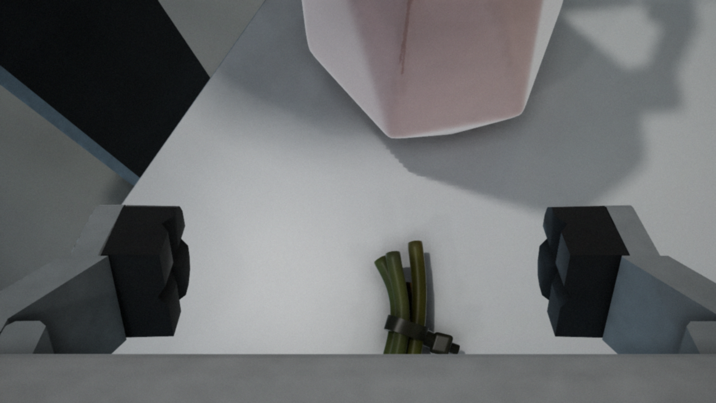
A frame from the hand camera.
From where the camera sits, does point (439, 118) lie nearer than point (84, 365)? Answer: no
Depth check: is point (583, 270) in front of point (460, 113) from the camera's point of view? Answer: yes
Distance of point (322, 85) from camera < 18 cm? Answer: no
